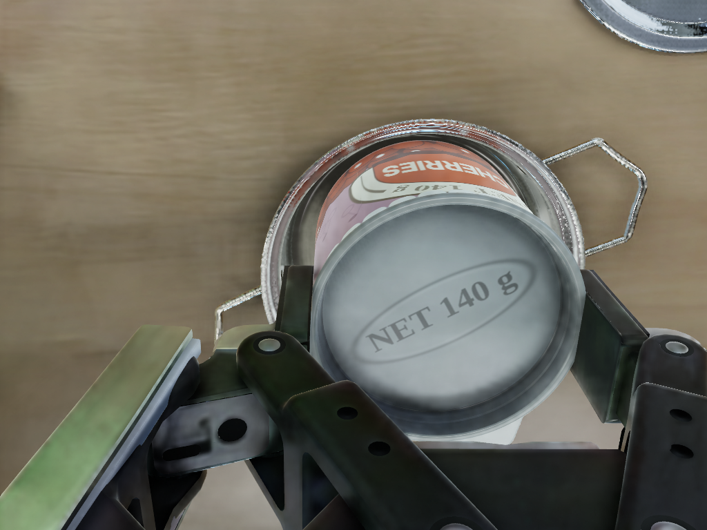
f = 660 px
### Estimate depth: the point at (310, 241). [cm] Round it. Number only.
23

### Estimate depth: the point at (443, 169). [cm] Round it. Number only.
16

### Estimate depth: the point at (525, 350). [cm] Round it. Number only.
17

